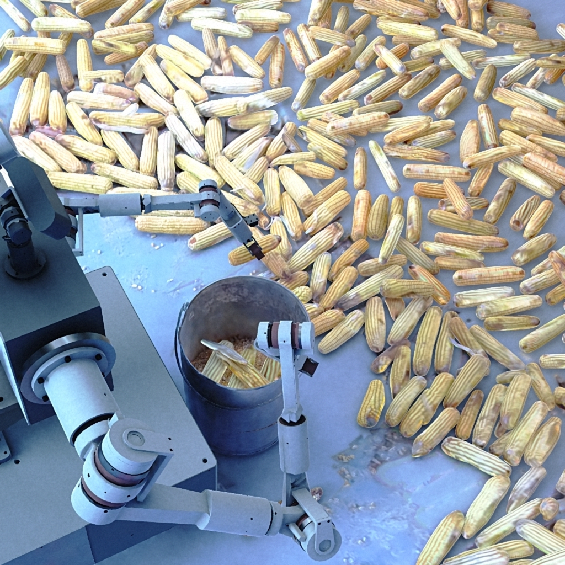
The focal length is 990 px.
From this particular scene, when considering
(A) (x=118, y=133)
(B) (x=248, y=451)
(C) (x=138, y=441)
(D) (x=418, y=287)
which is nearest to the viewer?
(C) (x=138, y=441)

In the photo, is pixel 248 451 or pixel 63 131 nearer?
pixel 248 451

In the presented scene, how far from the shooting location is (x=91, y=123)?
2.987m

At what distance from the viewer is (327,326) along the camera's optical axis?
262.0 centimetres

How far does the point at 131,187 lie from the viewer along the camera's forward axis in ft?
9.510

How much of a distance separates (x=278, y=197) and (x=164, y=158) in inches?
14.27

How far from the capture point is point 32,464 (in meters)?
1.932

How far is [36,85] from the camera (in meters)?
3.082

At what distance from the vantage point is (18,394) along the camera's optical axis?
5.614ft

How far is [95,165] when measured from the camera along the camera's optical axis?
291.9 cm

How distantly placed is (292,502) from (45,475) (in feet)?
1.640

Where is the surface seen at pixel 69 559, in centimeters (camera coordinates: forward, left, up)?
(194.1, 41.8, -54.4)

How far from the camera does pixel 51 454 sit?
1947mm

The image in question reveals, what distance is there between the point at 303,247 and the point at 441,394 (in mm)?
576

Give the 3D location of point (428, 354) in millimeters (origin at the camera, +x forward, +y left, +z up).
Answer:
(2575, -380, -188)

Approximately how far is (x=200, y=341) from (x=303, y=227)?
577 millimetres
